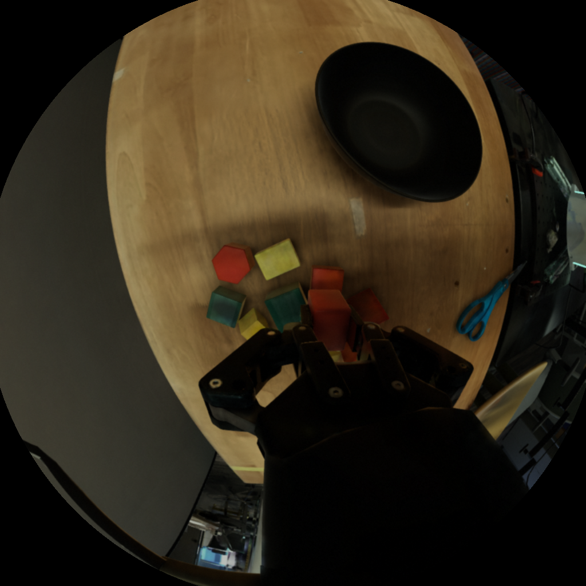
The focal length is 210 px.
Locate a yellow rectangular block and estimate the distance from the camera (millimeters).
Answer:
(284, 252), 200 millimeters

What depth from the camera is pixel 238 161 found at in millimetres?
187

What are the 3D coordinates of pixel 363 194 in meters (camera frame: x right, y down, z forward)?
(0.074, -0.103, 0.199)

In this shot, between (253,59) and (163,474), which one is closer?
(253,59)

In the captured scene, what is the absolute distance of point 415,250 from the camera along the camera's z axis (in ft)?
0.713

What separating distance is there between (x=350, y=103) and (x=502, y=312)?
0.403m

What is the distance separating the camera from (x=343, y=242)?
216mm

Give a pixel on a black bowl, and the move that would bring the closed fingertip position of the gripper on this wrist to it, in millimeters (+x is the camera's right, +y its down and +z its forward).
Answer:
(430, 147), offset (131, -186, -4)

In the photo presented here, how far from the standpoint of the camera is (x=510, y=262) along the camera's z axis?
0.217 m

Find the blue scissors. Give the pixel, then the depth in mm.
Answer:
(497, 291), 224 mm

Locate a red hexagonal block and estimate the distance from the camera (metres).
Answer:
(236, 254), 0.192 metres

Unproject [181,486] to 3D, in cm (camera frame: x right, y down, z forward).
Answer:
(-43.1, 74.8, 49.5)

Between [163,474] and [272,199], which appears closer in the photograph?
[272,199]

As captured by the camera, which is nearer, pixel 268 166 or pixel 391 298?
pixel 268 166

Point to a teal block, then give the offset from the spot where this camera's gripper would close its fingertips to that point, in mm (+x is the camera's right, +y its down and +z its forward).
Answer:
[226, 299], offset (-95, -12, 39)

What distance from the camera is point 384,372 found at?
0.078 meters

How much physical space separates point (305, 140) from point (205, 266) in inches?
6.93

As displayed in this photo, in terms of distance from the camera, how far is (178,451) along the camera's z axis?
571 millimetres

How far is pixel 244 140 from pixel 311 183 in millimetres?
87

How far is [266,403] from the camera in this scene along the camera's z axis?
0.964 feet

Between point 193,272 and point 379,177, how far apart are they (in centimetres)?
22.8

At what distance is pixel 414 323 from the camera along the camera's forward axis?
0.249 m
